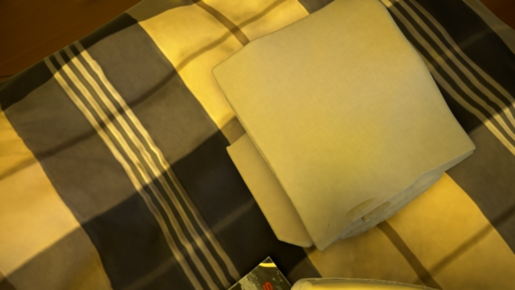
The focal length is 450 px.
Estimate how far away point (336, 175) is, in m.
0.404
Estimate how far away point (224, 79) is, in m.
0.431
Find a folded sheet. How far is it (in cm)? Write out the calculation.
Position in the image: (372, 100)
Endpoints: (291, 23), (402, 208)
Size in pixels = √((402 - 291)² + (208 - 23)²) = 216 px
Physical size ≈ 20.5 cm
Depth = focal length × physical size / size in pixels = 450 × 20.5 / 216 = 42.7 cm
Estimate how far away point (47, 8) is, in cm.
128.3
